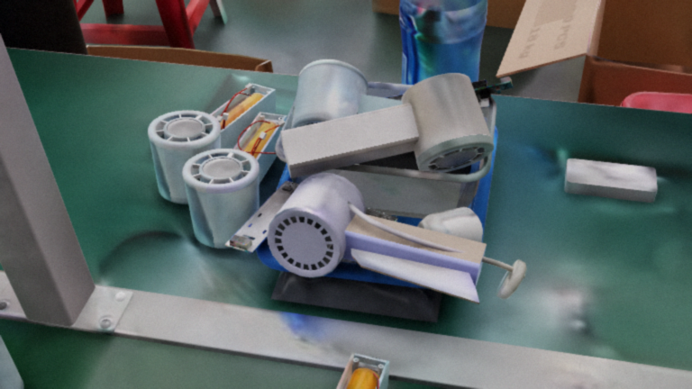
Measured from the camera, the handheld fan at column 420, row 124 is 607 mm away.
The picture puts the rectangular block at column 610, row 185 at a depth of 679 mm.
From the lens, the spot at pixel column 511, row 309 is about 602 mm away.
